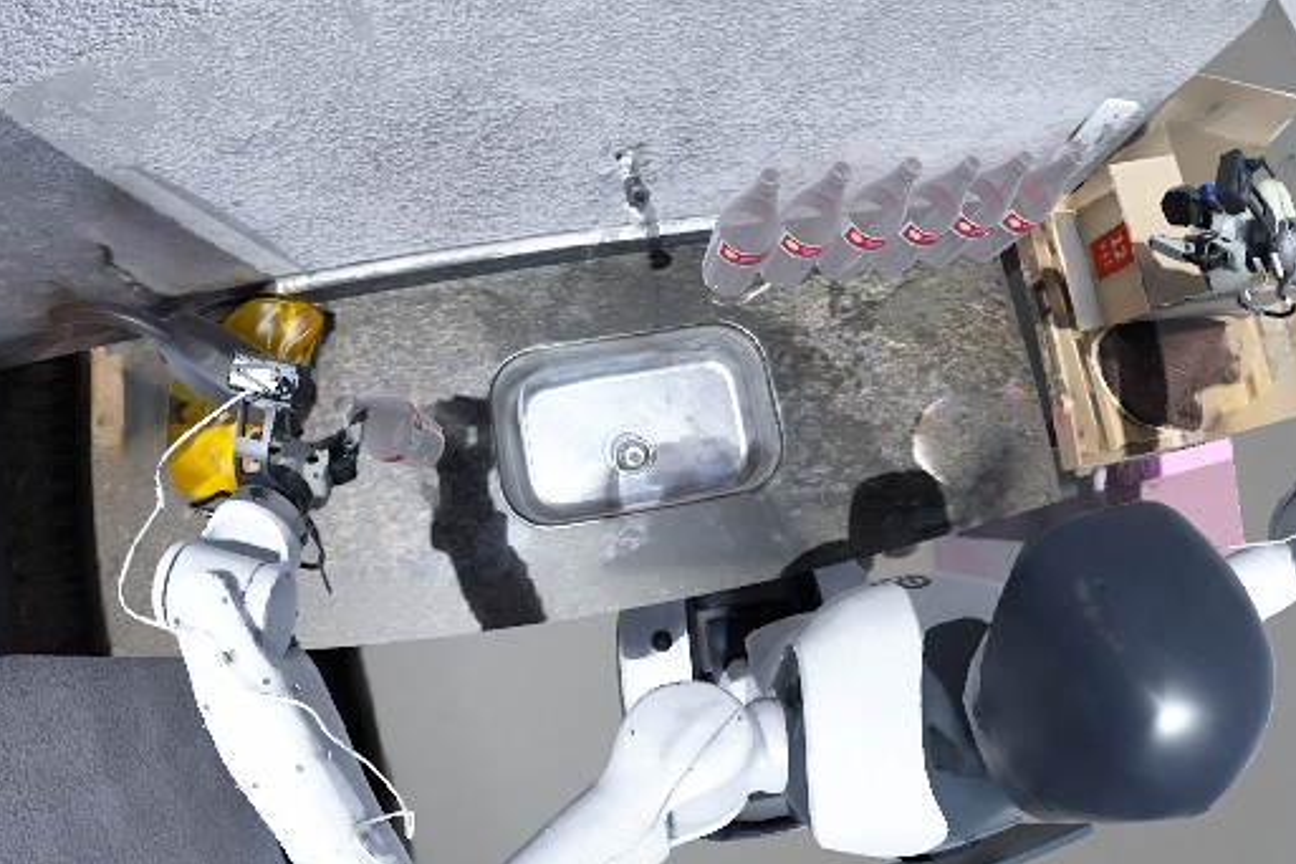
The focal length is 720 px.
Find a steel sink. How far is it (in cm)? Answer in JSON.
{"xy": [569, 466], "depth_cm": 115.6}
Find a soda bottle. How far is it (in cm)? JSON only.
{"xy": [792, 256], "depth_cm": 99.6}
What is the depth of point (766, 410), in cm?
112.0
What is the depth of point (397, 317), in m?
1.022
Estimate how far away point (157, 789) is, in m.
1.032
